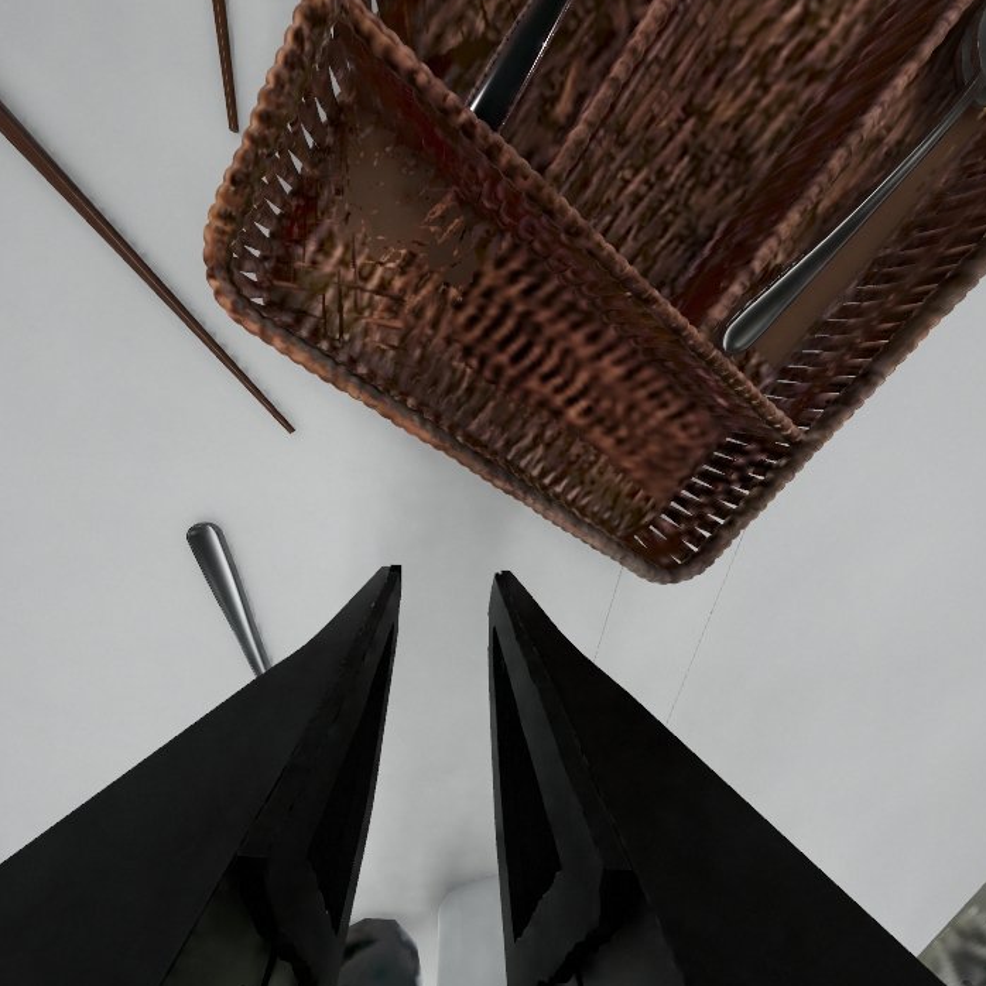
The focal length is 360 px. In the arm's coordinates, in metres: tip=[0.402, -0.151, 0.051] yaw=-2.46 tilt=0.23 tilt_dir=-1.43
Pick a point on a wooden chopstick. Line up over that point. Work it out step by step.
Wooden chopstick: at (0, 120)
Going straight down, the gripper lands at: (428, 473)
Error right in the picture ~ -0.158 m
Error up in the picture ~ 0.128 m
Picture right, in the arm's axes = (cos(yaw), sin(yaw)) = (cos(-2.46), sin(-2.46)) = (-0.777, -0.630)
Picture up, in the arm's axes = (-sin(yaw), cos(yaw)) = (0.630, -0.777)
Move = error right * picture right + error up * picture up = -0.158 * (-0.777, -0.630) + 0.128 * (0.630, -0.777) = (0.203, 0.000) m
Target = tip + move = (0.402, -0.151) + (0.203, 0.000) = (0.605, -0.151) m
Length of the move = sqrt(0.203**2 + 0.000**2) = 0.203 m
Lined up before the move (within 0.02 m)? 0.203 >= 0.02, so no
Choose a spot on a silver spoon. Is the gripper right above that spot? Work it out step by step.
Silver spoon: at (985, 51)
Going straight down, the gripper lands at: (428, 473)
Error right in the picture ~ 0.213 m
Error up in the picture ~ 0.189 m
Picture right, in the arm's axes = (cos(yaw), sin(yaw)) = (cos(-2.46), sin(-2.46)) = (-0.777, -0.630)
Picture up, in the arm's axes = (-sin(yaw), cos(yaw)) = (0.630, -0.777)
Move = error right * picture right + error up * picture up = 0.213 * (-0.777, -0.630) + 0.189 * (0.630, -0.777) = (-0.046, -0.281) m
Target = tip + move = (0.402, -0.151) + (-0.046, -0.281) = (0.356, -0.432) m
Length of the move = sqrt((-0.046)**2 + (-0.281)**2) = 0.285 m
Lined up (within 0.02 m)? 0.285 >= 0.02, so no
